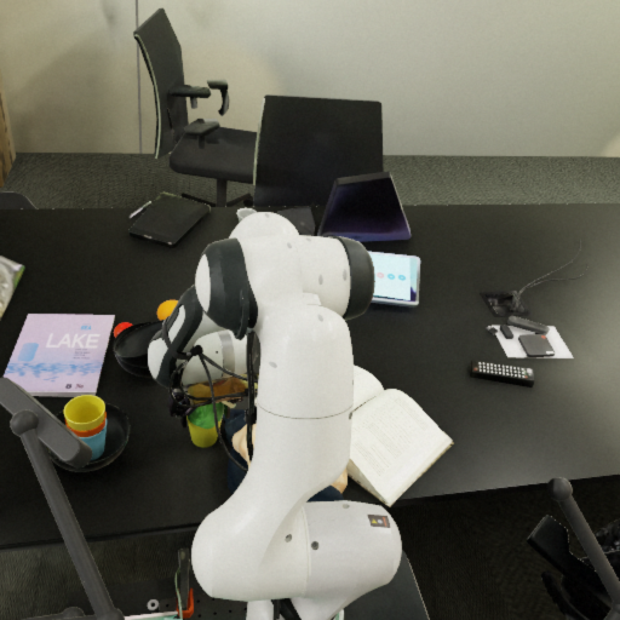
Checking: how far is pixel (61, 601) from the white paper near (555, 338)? Roughly 1.57 metres.
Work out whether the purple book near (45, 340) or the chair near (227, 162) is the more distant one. The chair.
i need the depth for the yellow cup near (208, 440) Roughly 1.41 metres.
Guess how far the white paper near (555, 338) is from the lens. Roughly 1.86 metres.
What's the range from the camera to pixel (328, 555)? Roughly 0.76 metres.
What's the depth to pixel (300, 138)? Roughly 2.43 metres.
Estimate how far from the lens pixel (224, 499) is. Roughly 1.33 metres.
